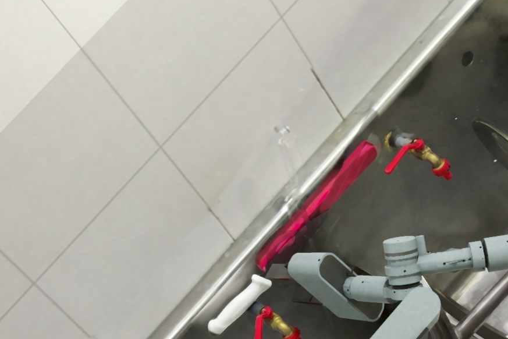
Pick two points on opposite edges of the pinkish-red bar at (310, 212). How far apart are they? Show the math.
Physical span ≈ 31.0 cm
Edge pixels: (260, 268), (373, 145)
Span in pixels = sqrt((373 - 260)^2 + (268 - 145)^2) = 167 px
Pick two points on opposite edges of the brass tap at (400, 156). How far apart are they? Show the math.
Physical span ≈ 9.0 cm
Edge pixels: (384, 170), (421, 139)
Span in pixels = sqrt((421 - 384)^2 + (170 - 139)^2) = 48 px
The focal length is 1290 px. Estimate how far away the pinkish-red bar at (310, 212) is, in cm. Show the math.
Depth = focal length * physical span / span in pixels = 1290 * 31.0 / 167 = 239.5 cm
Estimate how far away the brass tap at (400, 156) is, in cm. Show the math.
Depth = focal length * physical span / span in pixels = 1290 * 9.0 / 48 = 241.9 cm
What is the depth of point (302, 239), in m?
2.33
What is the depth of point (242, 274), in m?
2.31
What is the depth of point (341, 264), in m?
2.10
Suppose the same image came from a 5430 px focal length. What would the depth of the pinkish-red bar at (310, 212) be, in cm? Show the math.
Depth = focal length * physical span / span in pixels = 5430 * 31.0 / 167 = 1008.0 cm
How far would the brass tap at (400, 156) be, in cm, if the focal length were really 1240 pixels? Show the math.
Depth = focal length * physical span / span in pixels = 1240 * 9.0 / 48 = 232.5 cm
